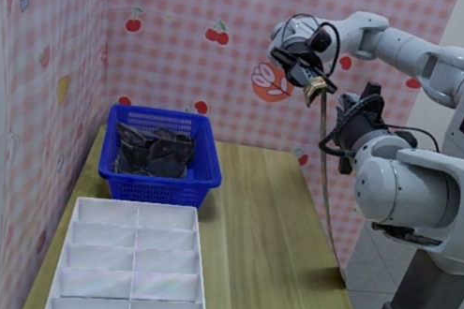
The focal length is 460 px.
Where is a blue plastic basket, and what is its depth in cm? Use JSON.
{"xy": [196, 176], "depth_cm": 118.8}
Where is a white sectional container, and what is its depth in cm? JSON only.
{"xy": [147, 265], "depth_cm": 86.9}
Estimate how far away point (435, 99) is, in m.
1.029
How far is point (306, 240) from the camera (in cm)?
108.8
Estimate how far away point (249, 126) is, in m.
1.422
